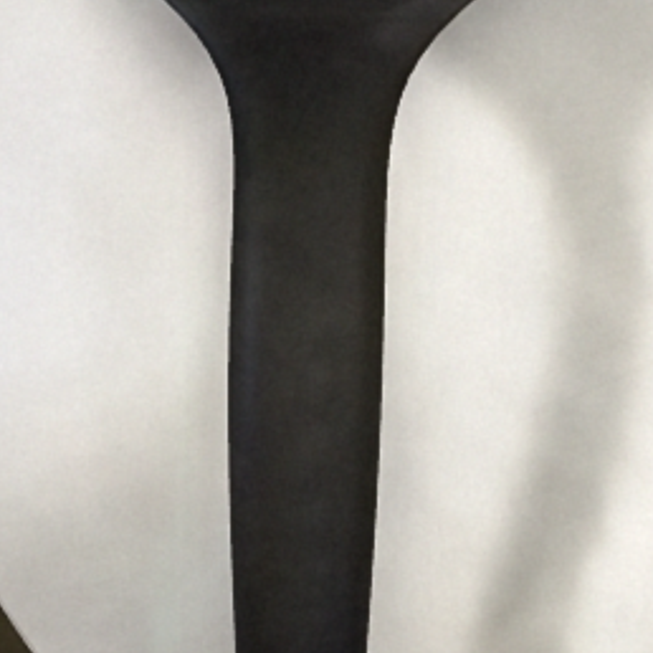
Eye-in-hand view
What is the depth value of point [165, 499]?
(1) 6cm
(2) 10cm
2

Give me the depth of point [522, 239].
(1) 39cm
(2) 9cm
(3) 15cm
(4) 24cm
2

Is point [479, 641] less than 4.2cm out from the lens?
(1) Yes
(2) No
2

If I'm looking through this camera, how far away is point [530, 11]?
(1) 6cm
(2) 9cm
2

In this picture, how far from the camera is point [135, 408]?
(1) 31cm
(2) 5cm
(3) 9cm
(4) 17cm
3

